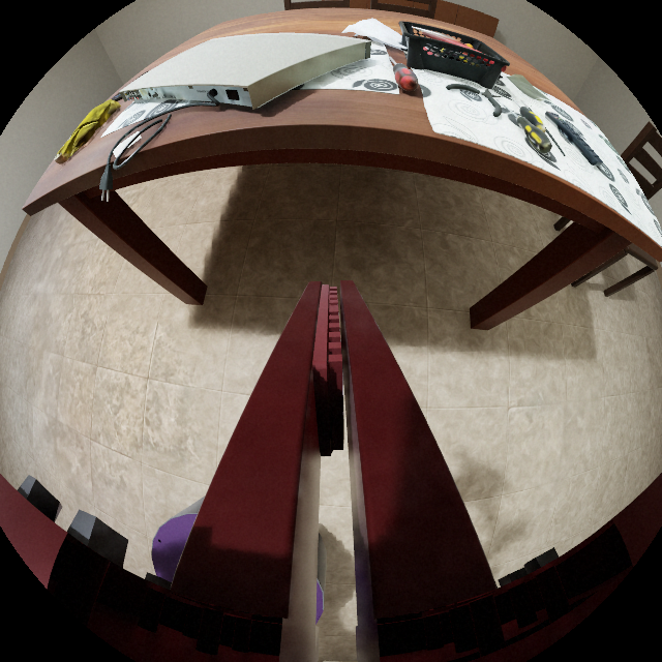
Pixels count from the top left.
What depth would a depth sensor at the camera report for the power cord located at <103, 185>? Approx. 9.1 in
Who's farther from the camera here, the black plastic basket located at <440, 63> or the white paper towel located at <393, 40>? The white paper towel
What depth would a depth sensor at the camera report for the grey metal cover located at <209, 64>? Approx. 8.7 in
